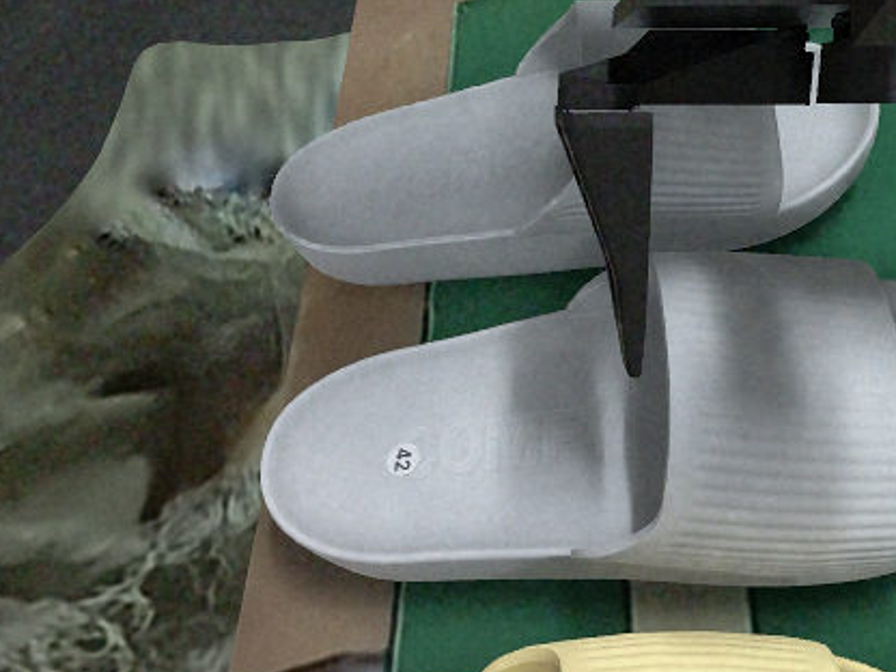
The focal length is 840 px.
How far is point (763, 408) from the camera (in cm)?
23.4
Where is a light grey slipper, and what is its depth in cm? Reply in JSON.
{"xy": [688, 472], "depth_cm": 23.0}
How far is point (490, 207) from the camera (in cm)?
36.1
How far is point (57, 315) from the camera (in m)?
0.598
